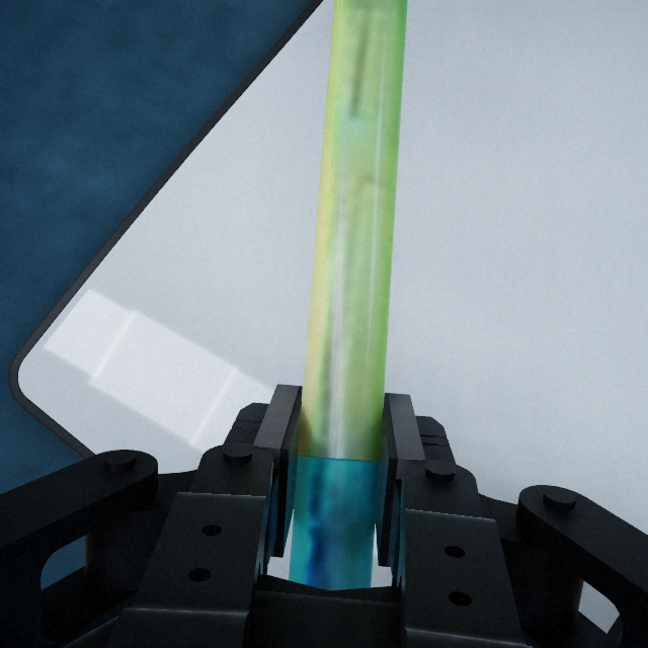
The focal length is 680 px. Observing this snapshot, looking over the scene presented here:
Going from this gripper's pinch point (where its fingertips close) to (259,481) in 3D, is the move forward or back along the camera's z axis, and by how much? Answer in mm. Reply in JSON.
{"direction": "back", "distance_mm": 45}

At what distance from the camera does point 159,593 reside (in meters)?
0.072

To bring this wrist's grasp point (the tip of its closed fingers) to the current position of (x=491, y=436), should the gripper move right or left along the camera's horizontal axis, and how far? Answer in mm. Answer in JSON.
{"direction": "right", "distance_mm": 55}

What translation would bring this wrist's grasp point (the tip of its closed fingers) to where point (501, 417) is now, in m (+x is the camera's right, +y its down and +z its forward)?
(0.059, 0.007, 0.086)

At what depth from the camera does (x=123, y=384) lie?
24.4cm

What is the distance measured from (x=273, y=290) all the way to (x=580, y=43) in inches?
6.05

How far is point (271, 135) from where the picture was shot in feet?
0.854

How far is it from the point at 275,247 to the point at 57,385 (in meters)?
0.094

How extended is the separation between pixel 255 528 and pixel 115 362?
6.87 inches

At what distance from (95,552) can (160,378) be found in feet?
0.460

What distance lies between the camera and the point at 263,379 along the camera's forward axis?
0.798 ft

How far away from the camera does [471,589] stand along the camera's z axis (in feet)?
0.248

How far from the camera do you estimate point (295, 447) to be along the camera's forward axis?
0.134 meters

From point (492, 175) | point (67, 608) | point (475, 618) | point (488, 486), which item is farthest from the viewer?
point (492, 175)

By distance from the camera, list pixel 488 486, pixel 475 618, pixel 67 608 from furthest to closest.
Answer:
pixel 488 486 → pixel 67 608 → pixel 475 618

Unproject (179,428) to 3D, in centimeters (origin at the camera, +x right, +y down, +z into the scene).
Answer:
(-5.1, 3.7, 24.1)

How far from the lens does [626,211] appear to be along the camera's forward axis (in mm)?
251

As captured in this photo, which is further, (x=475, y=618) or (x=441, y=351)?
(x=441, y=351)

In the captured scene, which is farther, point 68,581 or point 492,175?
point 492,175

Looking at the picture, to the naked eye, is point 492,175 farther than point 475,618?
Yes

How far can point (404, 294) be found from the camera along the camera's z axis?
0.812 ft

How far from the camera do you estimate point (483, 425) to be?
238mm

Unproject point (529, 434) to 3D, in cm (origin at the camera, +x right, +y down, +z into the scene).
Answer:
(7.2, 3.9, 23.7)

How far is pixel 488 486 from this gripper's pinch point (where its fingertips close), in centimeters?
10.2

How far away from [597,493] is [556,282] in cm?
7.5

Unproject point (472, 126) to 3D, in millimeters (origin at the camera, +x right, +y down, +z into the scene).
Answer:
(57, -76, 259)

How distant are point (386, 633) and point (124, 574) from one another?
0.050m
